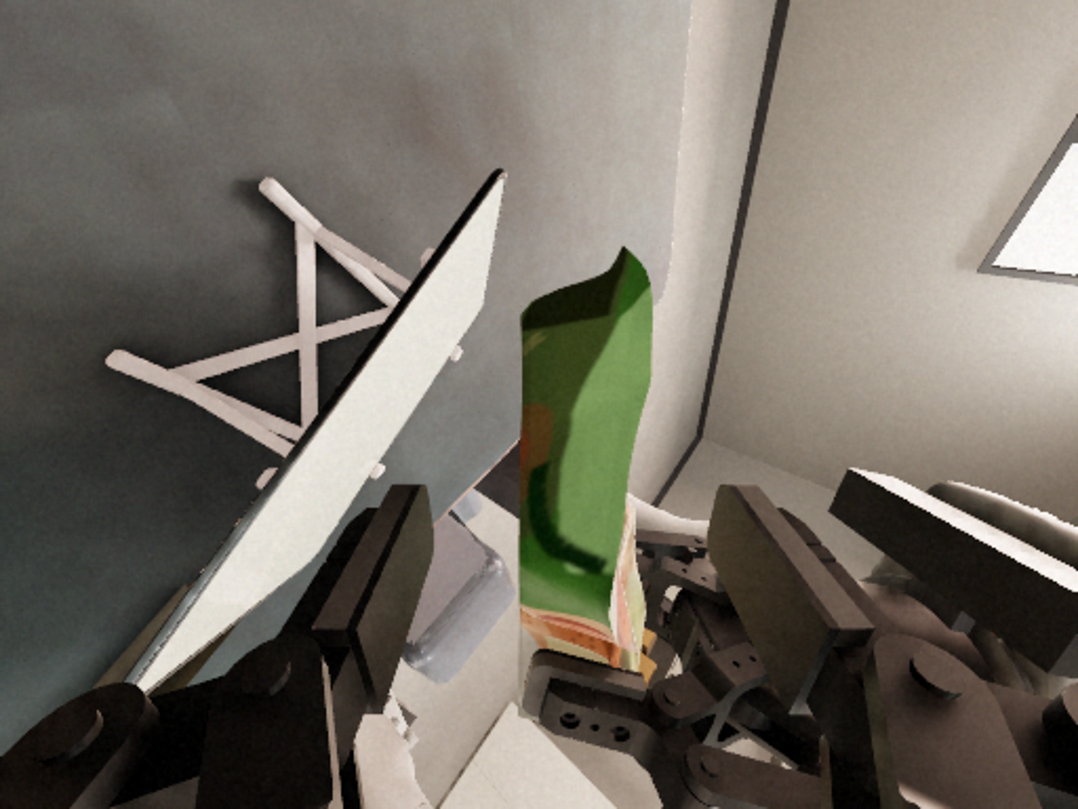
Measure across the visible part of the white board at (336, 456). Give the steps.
Actual size ≈ 30.4 cm
Endpoints: (185, 665), (496, 236)
Apparent size = √((496 - 185)² + (665 - 236)²) = 530 px
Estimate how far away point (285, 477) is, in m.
0.172
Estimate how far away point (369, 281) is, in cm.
33.5
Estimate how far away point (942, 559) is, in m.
0.148
